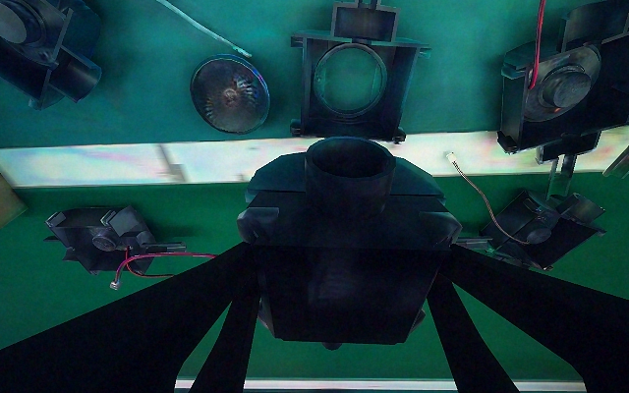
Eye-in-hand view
The dark round disc near (x=232, y=107) lies at roughly 172 millimeters from the camera.
For the fingertips to be even with the dark housing near (x=544, y=105), the arm must advance 92 millimeters.
Lining my fingers up with the white cord near (x=165, y=3) takes a sideways move of 93 millimeters to the left.
For alignment with the open black housing near (x=91, y=234), the direction of travel is left.
From the hand's current position, the dark round disc near (x=232, y=107) is to the left.
